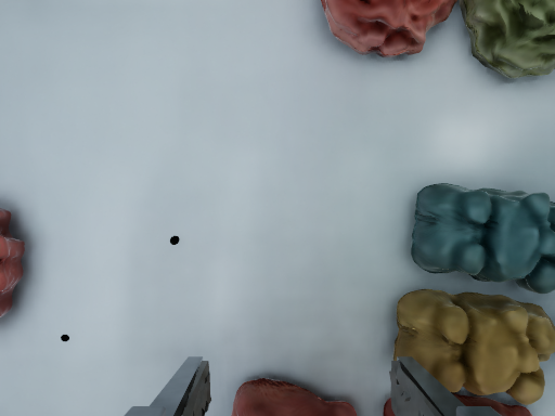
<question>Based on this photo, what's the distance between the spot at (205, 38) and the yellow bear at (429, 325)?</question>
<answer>~13.4 cm</answer>
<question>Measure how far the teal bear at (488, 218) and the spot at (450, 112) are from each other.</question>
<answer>~4.5 cm</answer>
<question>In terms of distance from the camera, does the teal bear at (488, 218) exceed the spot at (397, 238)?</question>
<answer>no</answer>
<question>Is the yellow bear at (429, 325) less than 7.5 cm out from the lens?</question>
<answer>no</answer>
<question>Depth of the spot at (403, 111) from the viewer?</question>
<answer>~15.2 cm</answer>
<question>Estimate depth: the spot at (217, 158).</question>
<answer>~15.2 cm</answer>
